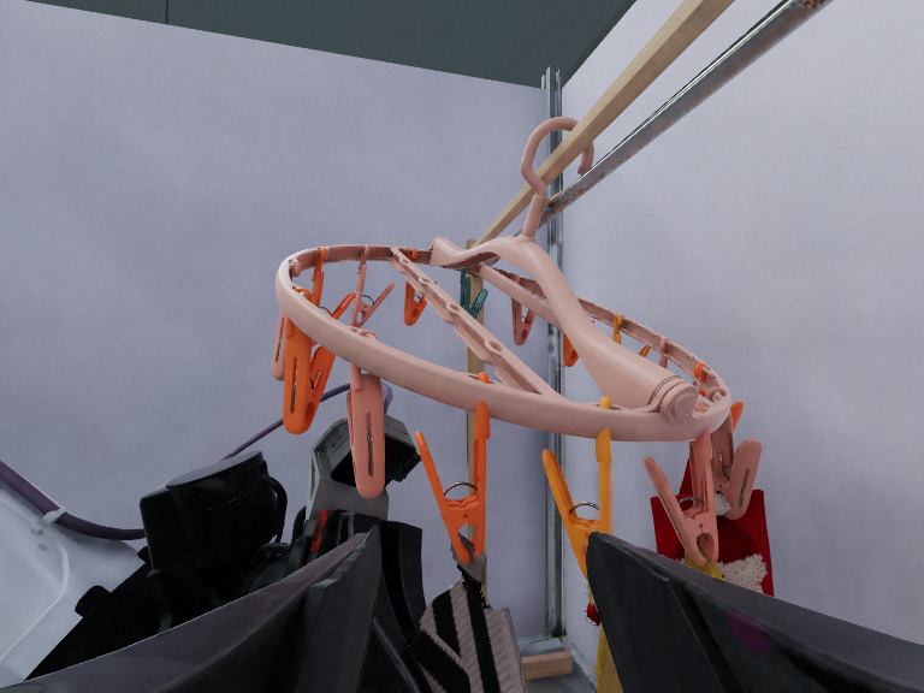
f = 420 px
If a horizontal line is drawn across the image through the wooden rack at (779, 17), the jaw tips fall below it.
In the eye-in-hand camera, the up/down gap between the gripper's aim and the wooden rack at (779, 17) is 114 millimetres up.
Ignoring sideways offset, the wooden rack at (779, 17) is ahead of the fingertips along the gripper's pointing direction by 98 millimetres.
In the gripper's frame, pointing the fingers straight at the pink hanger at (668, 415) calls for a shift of 90 millimetres right and 35 millimetres down.
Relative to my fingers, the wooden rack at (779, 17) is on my right.
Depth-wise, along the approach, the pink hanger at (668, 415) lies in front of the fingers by 87 millimetres.
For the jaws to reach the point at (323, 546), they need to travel 77 millimetres left, 107 millimetres down and 72 millimetres forward.
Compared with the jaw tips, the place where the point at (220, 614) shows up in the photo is lower.
